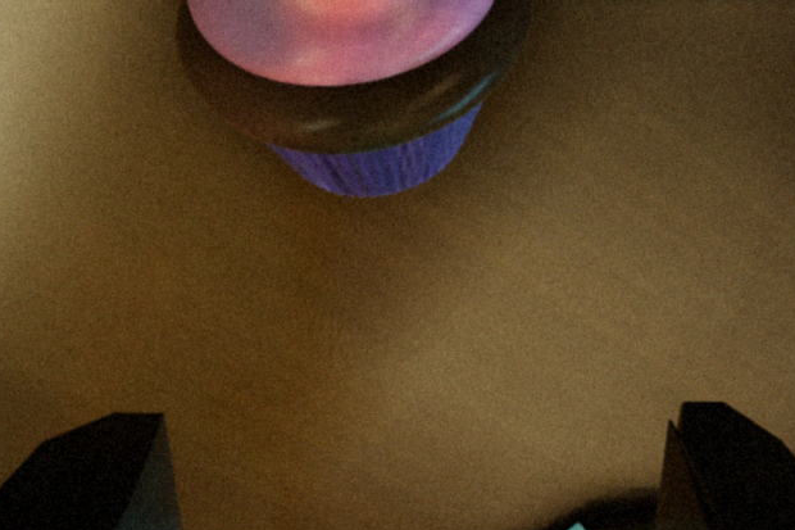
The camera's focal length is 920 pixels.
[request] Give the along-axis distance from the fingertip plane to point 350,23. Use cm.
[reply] 3.2 cm
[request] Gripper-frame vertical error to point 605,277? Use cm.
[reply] down 1.9 cm
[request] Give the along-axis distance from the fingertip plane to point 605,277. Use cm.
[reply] 8.1 cm
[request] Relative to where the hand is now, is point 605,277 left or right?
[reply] right
